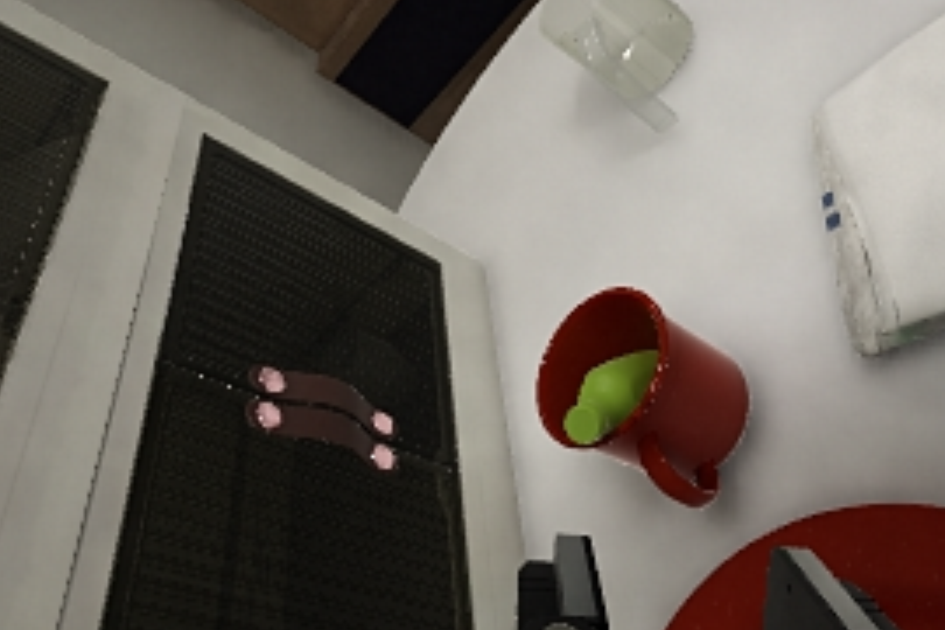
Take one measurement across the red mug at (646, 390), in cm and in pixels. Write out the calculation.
Actual size ≈ 11.2 cm
Edge pixels: (550, 343), (741, 436)
Apparent size = √((741 - 550)² + (436 - 343)²) = 212 px
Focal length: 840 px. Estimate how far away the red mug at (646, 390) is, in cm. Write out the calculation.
Depth = focal length · actual size / apparent size = 840 · 11.2 / 212 = 44.4 cm
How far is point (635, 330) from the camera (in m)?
0.471
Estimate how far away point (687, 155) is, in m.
0.567
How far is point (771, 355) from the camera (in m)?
0.451
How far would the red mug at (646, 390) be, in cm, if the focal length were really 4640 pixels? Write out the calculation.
Depth = focal length · actual size / apparent size = 4640 · 11.2 / 212 = 245.1 cm
